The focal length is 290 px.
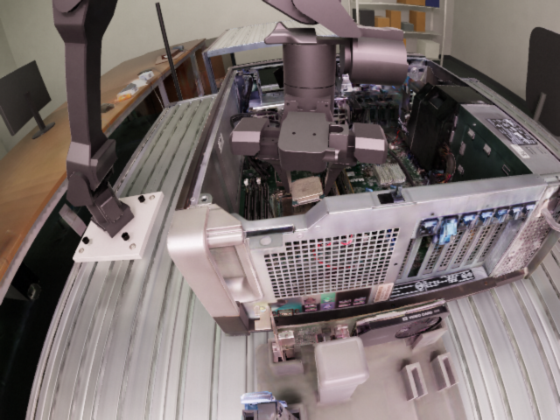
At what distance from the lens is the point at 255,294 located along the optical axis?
0.909 ft

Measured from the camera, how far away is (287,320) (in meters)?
0.30

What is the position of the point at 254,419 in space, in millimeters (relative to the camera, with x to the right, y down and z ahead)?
(-13, 109, 120)

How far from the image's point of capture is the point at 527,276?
0.28 metres

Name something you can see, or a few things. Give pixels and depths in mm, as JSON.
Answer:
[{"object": "silver processor", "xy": [304, 194], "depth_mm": 382}]

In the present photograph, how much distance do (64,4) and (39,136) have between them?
1.77m

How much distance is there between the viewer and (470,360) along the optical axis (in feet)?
0.79

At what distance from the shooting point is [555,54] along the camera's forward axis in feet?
2.64

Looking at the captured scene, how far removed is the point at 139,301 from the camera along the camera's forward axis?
0.36m

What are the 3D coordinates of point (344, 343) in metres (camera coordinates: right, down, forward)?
(0.038, 0.079, 0.153)

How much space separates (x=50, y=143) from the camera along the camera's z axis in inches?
45.87

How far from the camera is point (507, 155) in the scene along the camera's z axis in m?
0.24

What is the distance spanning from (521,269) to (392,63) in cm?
31.8

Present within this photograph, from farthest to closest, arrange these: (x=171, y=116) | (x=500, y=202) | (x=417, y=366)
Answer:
(x=171, y=116) → (x=417, y=366) → (x=500, y=202)

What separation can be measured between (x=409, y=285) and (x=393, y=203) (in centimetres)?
16.3

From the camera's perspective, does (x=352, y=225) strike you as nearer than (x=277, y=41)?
Yes

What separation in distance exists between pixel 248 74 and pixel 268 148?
0.27 meters

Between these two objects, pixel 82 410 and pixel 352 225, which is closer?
pixel 352 225
